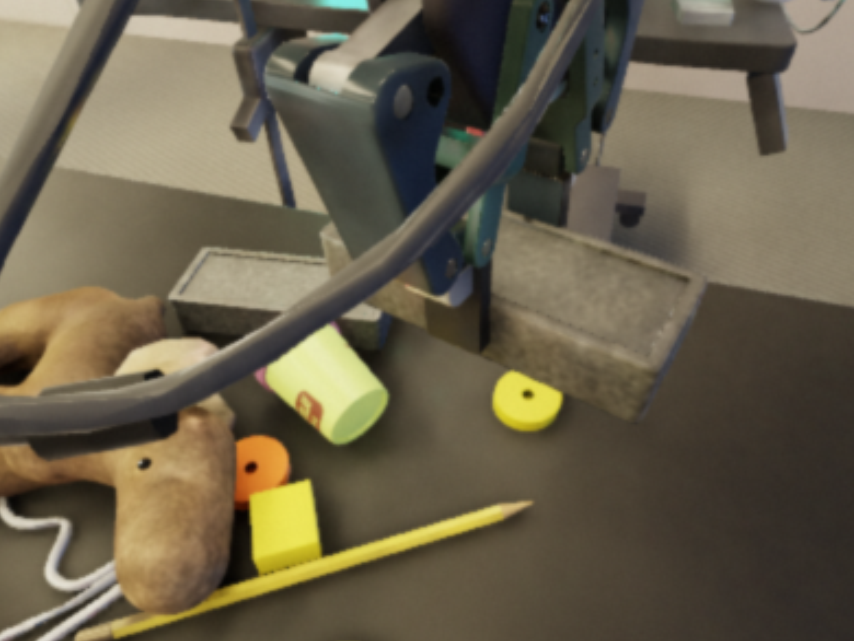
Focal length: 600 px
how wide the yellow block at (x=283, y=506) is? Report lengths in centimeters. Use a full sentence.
The real-world width of the yellow block at (x=283, y=506) is close to 2.8 centimetres.
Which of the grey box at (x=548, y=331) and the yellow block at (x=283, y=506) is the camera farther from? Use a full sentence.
Ranking the grey box at (x=548, y=331) and the yellow block at (x=283, y=506) by depth, the farther comes out as the yellow block.
